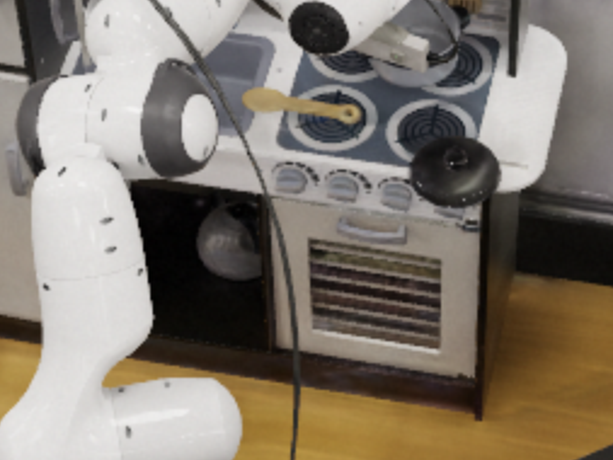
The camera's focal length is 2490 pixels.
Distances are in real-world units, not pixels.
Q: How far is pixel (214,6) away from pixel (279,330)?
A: Approximately 3.2 feet.
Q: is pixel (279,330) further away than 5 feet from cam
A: Yes.
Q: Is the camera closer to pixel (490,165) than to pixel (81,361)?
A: No.
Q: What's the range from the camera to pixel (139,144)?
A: Approximately 8.3 feet.
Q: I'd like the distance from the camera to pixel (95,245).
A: Approximately 8.2 feet.
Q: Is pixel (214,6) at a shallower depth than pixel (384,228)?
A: Yes.
